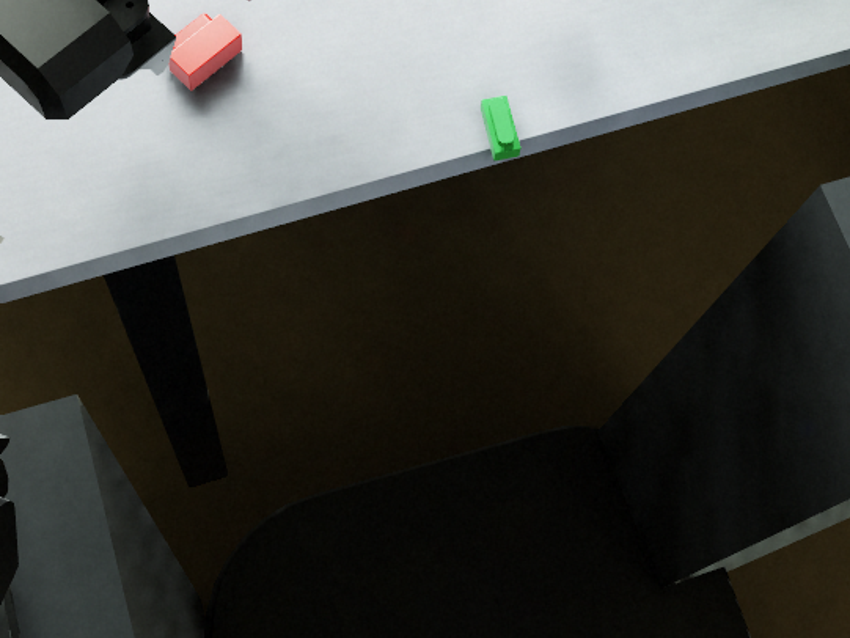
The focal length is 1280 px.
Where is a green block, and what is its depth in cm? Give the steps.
Pixel: (508, 140)
Opposite edges: (493, 97), (508, 158)
Size in pixels = sqrt((508 - 493)^2 + (158 - 97)^2) = 63 px
Real size: about 3.0 cm
Distance from the camera = focal length * real size / size in pixels = 1280 * 3.0 / 63 = 61.0 cm
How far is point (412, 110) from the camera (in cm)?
61.3
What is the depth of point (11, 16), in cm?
46.0
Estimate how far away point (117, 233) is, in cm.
56.8
